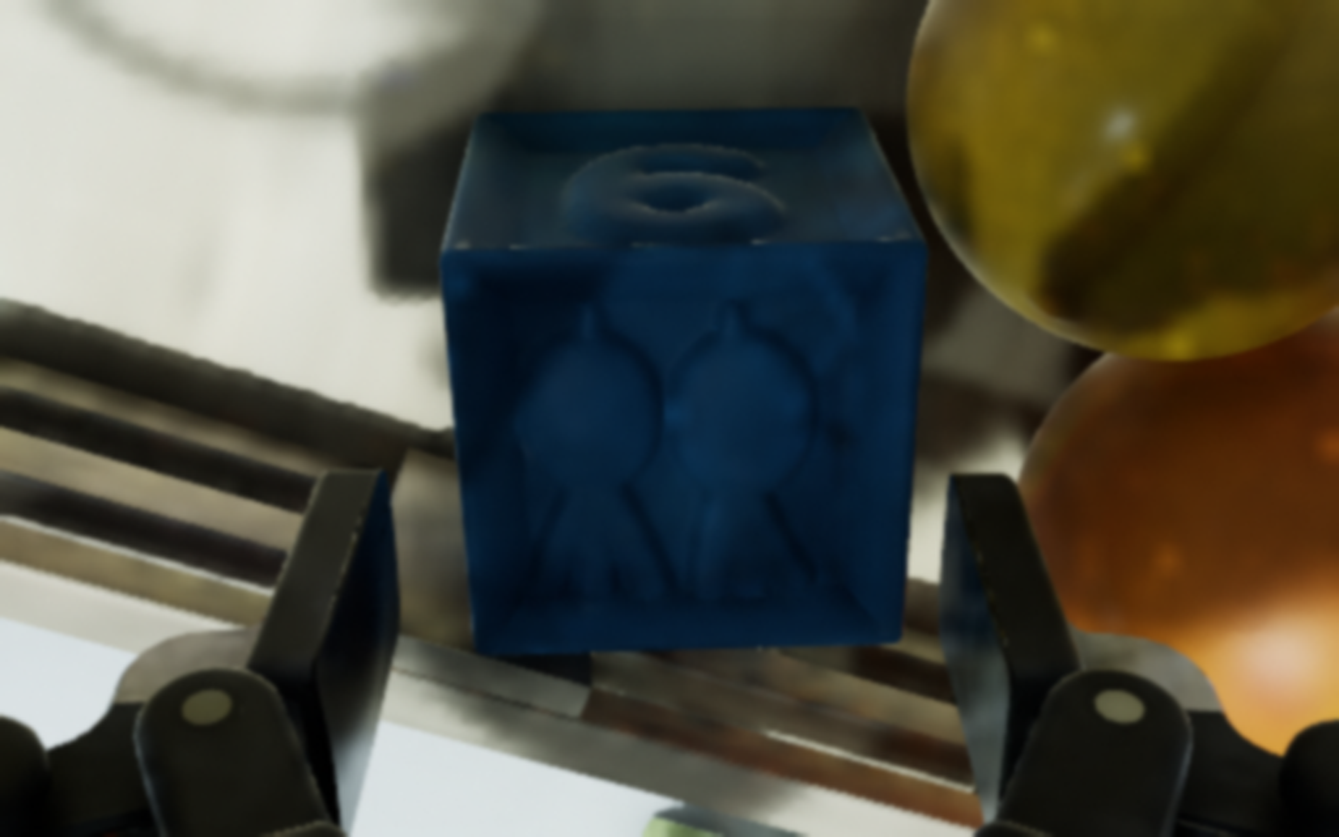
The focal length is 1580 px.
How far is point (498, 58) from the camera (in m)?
0.215
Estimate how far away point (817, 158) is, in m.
0.210
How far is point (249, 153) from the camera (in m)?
0.220
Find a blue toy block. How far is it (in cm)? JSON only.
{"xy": [647, 320], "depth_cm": 18.0}
